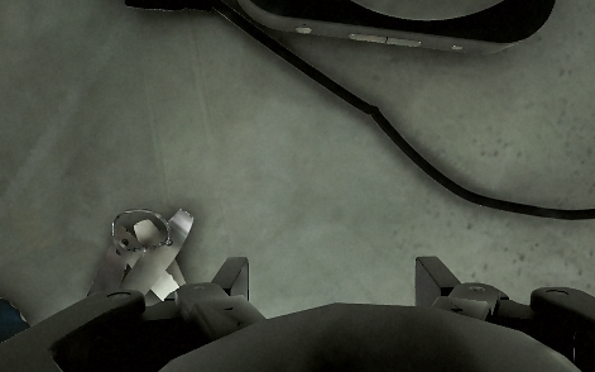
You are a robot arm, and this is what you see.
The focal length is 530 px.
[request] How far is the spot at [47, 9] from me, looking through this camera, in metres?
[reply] ~0.29 metres
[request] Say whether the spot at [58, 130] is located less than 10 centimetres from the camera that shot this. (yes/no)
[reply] no
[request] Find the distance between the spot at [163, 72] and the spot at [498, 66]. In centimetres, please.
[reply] ~20 centimetres
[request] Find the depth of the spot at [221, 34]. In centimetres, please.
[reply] ~30 centimetres
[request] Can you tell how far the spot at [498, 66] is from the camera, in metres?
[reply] ~0.31 metres
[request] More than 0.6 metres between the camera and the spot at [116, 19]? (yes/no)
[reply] no
